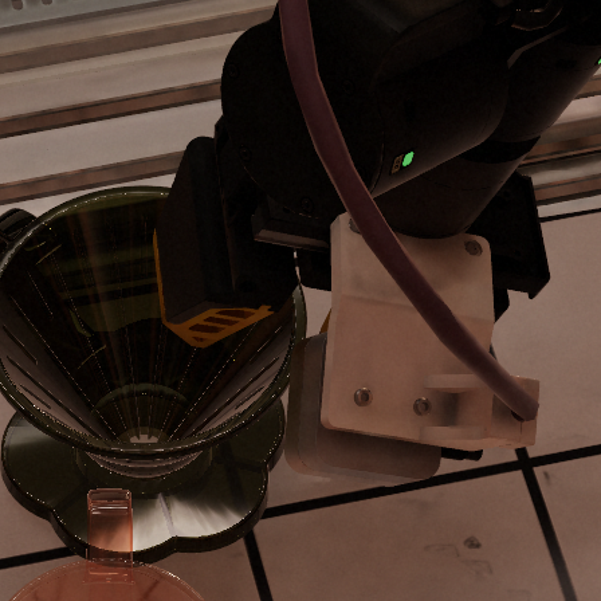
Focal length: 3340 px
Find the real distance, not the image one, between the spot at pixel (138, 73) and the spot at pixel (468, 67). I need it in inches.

13.7 in

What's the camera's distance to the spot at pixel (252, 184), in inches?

40.1 in

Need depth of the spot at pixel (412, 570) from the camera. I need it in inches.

44.4 in

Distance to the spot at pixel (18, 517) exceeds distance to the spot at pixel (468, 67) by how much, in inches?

8.5 in

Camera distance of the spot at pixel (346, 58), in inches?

35.0 in

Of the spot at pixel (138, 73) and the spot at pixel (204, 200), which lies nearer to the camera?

the spot at pixel (204, 200)

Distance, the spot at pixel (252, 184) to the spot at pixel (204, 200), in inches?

1.2 in

